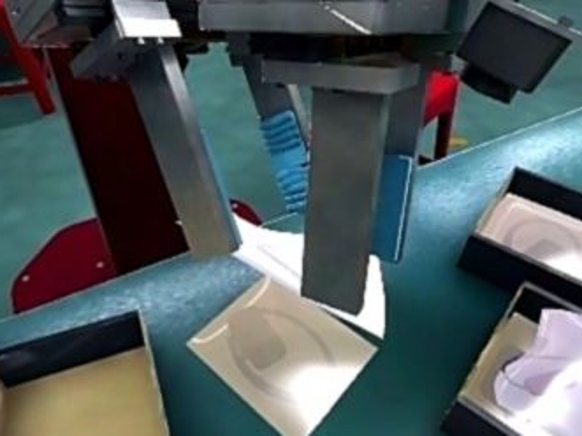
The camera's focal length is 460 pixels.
Query: How far is the spot at [159, 373] from the beige square packet @ [275, 363] in cm? Roughly is fine. Digits only.
Result: 7
Query: checking depth order, the spot at [524, 190] or the beige square packet @ [275, 363] nearer the camera?
Result: beige square packet @ [275, 363]
Query: Tell me the distance from the viewpoint to the spot at [459, 248]. [cm] Roughly is fine. Digits only.
Result: 38
Query: So how far away from us is the spot at [85, 422] in this picture in cm? Roughly is fine. Digits only.
Result: 25
Query: Of the two, the spot at [540, 280] and the spot at [159, 373], which one is farther back?
Result: spot at [540, 280]
